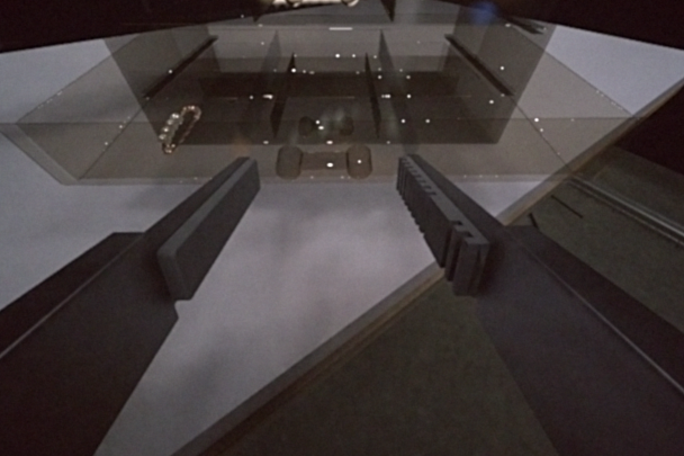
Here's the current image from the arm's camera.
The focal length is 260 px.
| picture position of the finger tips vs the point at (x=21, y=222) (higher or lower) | higher |
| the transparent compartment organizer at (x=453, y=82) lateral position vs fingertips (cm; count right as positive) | +6.8 |
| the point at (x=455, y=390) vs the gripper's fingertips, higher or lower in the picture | lower |
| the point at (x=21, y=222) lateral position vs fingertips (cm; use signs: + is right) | -16.2 |
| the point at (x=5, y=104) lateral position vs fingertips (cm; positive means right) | -28.7 |
